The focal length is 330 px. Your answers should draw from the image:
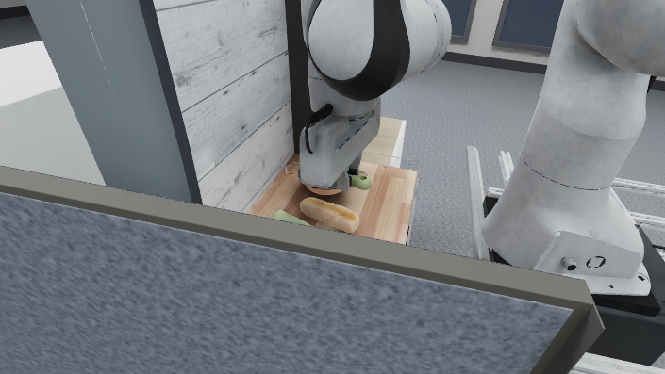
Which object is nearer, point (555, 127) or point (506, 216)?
point (555, 127)

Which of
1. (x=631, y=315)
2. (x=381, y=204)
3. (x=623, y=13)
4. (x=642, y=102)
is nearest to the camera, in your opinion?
(x=623, y=13)

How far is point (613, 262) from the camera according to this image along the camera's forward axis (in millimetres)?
381

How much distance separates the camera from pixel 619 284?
391 mm

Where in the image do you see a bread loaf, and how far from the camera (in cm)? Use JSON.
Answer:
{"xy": [308, 208], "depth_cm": 52.7}

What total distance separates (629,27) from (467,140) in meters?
1.863

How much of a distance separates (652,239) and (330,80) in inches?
68.44

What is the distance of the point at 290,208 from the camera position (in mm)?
558

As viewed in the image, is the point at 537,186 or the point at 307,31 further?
the point at 537,186

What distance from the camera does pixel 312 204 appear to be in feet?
1.723

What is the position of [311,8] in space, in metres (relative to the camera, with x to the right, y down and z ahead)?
(-0.017, -0.156, 0.280)

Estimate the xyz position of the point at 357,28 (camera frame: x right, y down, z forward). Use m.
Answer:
(0.020, -0.125, 0.249)

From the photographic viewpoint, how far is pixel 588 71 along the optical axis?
1.042 ft

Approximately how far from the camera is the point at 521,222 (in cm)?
40.2

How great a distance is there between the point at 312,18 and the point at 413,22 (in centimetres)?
8.7

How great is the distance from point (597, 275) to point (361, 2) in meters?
0.446

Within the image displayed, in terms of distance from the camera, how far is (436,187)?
5.157 ft

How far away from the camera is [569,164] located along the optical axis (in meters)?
0.330
